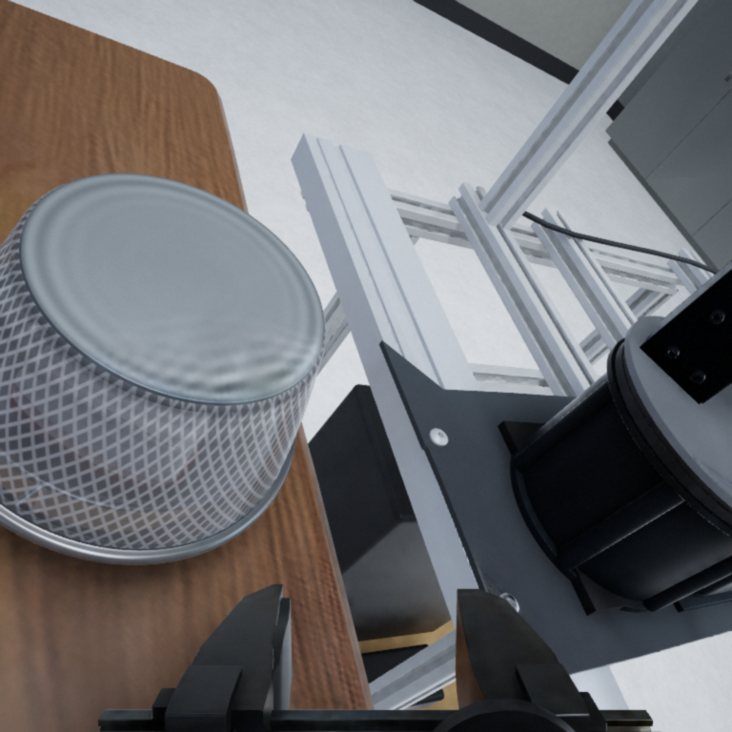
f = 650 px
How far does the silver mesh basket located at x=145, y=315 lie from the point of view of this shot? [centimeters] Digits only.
15.6
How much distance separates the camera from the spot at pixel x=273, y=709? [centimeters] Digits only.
12.6
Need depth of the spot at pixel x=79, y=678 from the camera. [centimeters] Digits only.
17.7
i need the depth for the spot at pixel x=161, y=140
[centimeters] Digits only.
35.7
